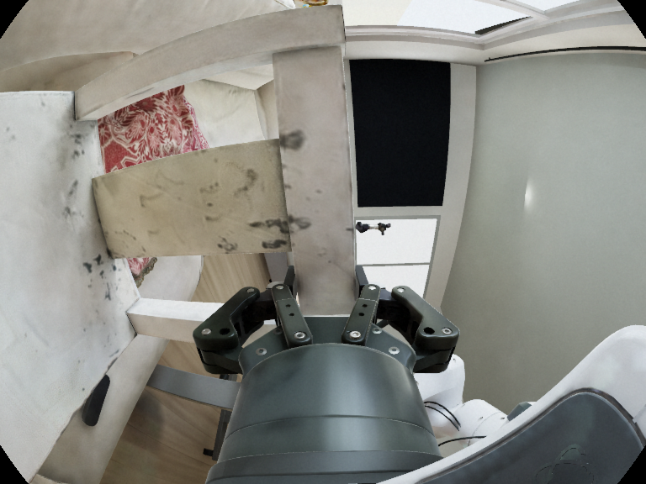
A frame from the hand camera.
the surface at (349, 155) observed depth: 16.0 cm
shallower of the surface at (193, 268) and the surface at (590, 276): the surface at (193, 268)
camera range to the surface at (259, 302): 16.0 cm
viewer distance to the surface at (161, 277): 56.2 cm
true distance the surface at (311, 302) to the surface at (161, 277): 53.4 cm
the surface at (311, 302) observed depth: 20.2 cm
